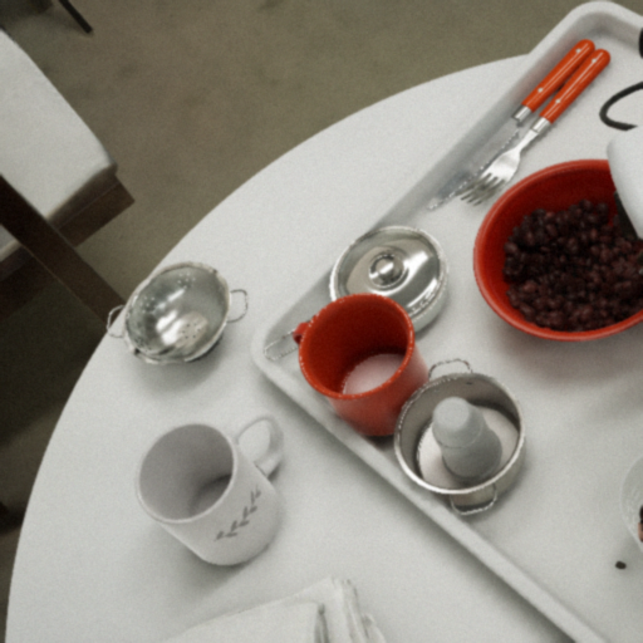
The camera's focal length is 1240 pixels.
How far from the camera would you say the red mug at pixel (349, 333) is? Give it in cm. about 98.3 cm
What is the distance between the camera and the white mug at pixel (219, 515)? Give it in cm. about 89.2 cm
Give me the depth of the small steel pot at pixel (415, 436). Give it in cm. about 95.7 cm
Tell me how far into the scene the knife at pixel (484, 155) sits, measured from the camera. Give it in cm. about 107.4 cm
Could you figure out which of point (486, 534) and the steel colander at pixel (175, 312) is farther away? the steel colander at pixel (175, 312)
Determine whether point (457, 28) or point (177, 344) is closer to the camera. point (177, 344)
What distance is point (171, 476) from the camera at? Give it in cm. about 96.0 cm
